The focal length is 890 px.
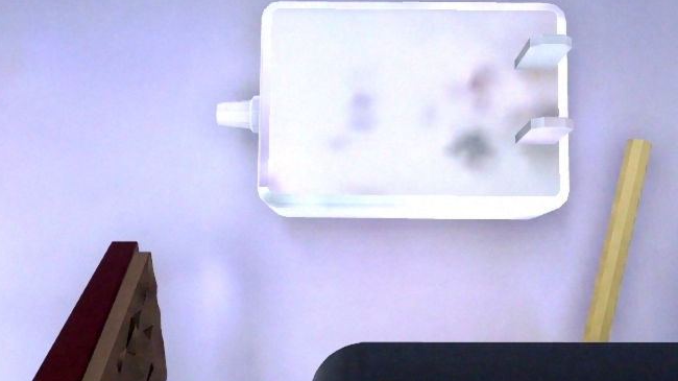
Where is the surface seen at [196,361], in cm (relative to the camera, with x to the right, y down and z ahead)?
(-2.7, 3.3, 17.2)

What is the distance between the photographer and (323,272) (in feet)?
0.567

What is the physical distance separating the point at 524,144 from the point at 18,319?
10.2 centimetres

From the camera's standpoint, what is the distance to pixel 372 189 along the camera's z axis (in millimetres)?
148

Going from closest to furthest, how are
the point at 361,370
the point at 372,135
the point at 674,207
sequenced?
the point at 361,370 → the point at 372,135 → the point at 674,207

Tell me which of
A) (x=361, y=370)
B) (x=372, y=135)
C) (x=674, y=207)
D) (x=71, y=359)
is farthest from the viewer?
(x=674, y=207)

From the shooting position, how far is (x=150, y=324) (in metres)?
0.120

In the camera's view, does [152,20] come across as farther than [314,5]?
Yes

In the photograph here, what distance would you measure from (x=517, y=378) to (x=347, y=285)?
0.132 m

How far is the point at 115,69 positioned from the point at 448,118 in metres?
0.071

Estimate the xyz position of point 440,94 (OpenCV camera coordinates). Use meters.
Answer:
(0.017, -0.016, 0.149)

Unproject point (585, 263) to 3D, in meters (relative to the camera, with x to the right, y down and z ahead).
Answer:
(0.048, 0.014, 0.171)

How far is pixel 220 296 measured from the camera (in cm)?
17.3

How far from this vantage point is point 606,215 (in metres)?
0.172

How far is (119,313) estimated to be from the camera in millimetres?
109

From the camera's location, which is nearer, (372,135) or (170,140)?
(372,135)

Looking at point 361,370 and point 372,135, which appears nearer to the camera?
point 361,370

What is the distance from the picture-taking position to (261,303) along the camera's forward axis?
173mm

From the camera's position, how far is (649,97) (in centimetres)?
17.5

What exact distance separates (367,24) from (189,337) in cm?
6.9

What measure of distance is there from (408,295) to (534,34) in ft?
0.181

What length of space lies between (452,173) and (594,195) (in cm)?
4.0

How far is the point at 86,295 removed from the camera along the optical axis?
111mm
